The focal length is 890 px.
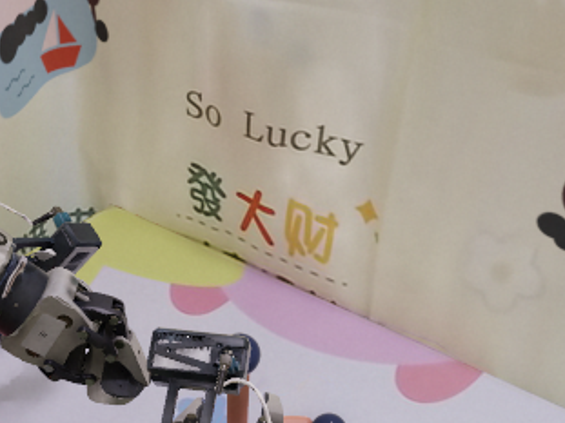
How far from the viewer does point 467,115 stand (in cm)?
84.3

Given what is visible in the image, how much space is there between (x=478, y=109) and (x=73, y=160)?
1.896ft

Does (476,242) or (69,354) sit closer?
(69,354)

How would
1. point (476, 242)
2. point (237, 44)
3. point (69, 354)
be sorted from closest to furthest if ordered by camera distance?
point (69, 354) < point (476, 242) < point (237, 44)

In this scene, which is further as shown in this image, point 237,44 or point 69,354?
point 237,44

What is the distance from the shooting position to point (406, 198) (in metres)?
0.912

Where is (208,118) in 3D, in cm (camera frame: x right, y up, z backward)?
(-8.2, 10.2, -99.5)

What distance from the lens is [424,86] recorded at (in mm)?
858

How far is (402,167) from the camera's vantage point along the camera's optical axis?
2.964ft

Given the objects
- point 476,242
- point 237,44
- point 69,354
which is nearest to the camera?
point 69,354

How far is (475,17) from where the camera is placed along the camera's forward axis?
0.803 meters

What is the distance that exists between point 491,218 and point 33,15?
22.15 inches

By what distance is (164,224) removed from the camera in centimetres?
115.4

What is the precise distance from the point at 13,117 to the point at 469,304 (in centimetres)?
55.2

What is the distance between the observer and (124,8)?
3.501 ft

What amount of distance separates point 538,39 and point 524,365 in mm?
339

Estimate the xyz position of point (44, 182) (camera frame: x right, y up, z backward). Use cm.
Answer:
(-30.0, 3.6, -113.9)

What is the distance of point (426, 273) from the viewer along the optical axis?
0.932 m

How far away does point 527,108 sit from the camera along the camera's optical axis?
80.3 centimetres

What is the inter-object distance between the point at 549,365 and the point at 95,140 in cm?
65.1

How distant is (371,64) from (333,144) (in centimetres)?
9.6

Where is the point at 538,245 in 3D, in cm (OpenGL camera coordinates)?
(24.3, -3.3, -84.0)
